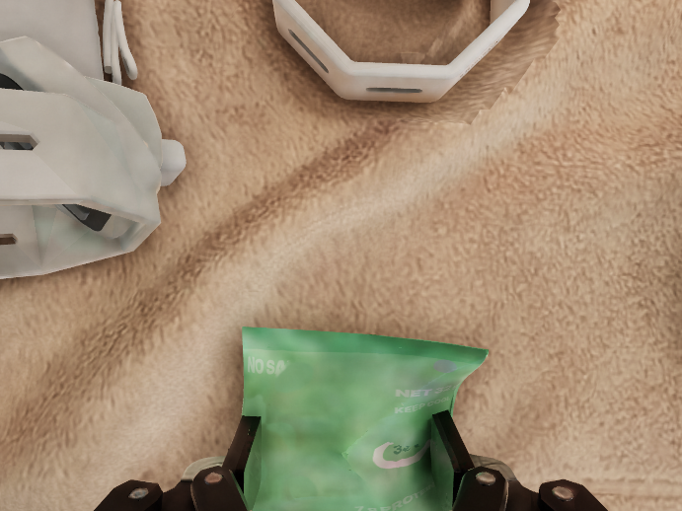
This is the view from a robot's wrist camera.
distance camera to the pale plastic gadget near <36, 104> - 0.116 meters
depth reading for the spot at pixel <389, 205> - 0.188 meters
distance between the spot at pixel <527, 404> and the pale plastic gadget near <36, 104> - 0.197 meters
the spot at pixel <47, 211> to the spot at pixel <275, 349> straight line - 0.103 meters
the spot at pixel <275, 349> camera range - 0.169 meters
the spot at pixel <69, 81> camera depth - 0.136 meters
